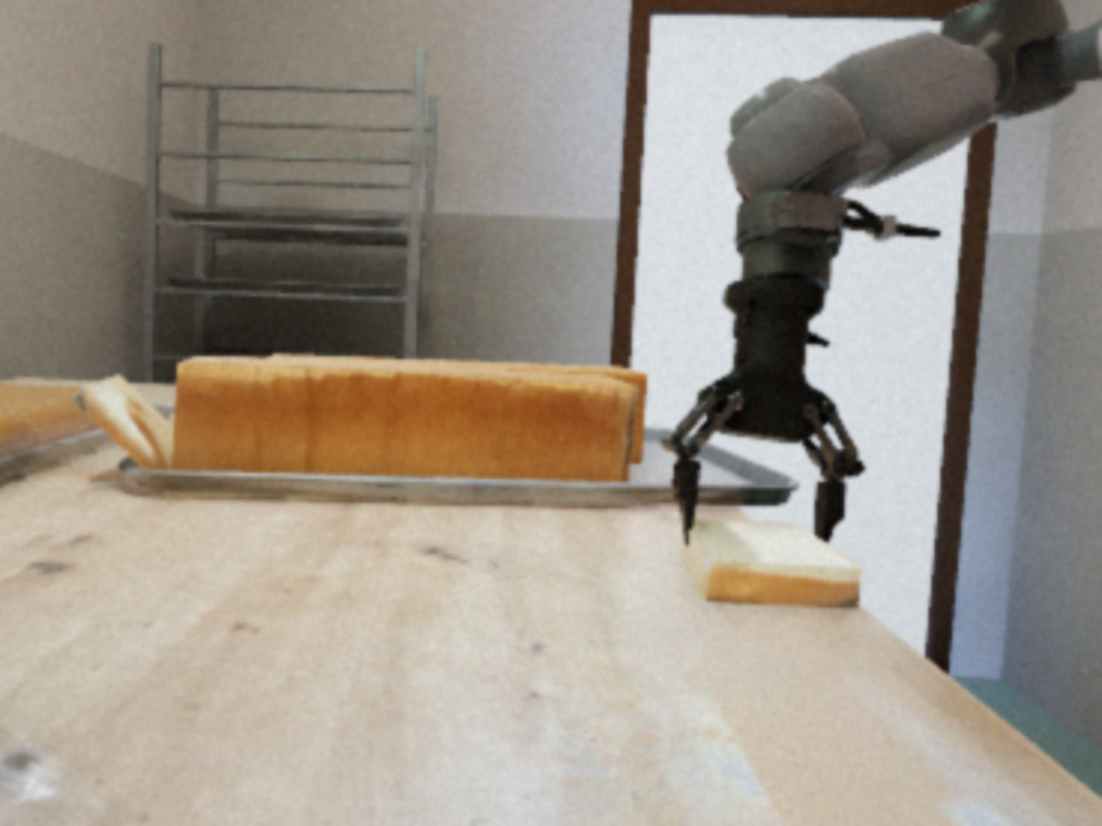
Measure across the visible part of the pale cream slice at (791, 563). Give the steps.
True span ≈ 11.1 cm
Edge pixels: (683, 559), (862, 567)
Span in the image = √((862 − 683)² + (567 − 559)²) = 179 px
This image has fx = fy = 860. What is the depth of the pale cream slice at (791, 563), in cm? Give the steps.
Distance from the camera = focal length × true span / span in the image = 860 × 11.1 / 179 = 53.3 cm
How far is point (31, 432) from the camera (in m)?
0.887
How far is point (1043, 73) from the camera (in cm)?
79.1
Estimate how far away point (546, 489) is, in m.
0.785
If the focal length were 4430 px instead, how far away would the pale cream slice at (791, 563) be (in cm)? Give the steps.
Distance from the camera = focal length × true span / span in the image = 4430 × 11.1 / 179 = 274.7 cm
